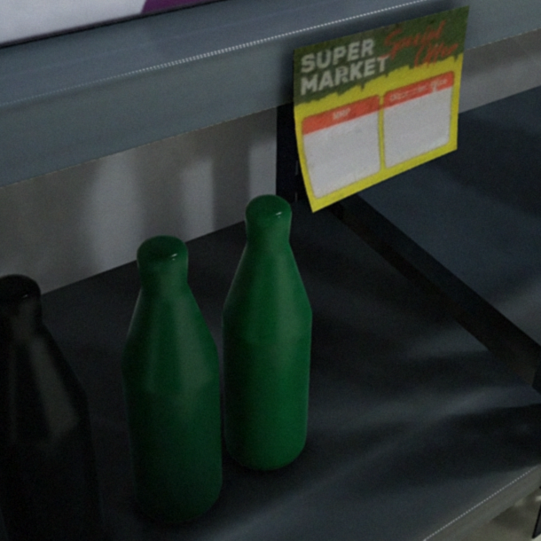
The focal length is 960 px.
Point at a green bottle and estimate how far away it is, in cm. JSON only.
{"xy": [265, 311], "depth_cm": 61.0}
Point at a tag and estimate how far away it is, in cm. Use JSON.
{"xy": [359, 82], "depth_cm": 38.3}
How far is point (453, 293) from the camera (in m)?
0.911
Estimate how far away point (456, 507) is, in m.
0.686
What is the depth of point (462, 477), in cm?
70.8
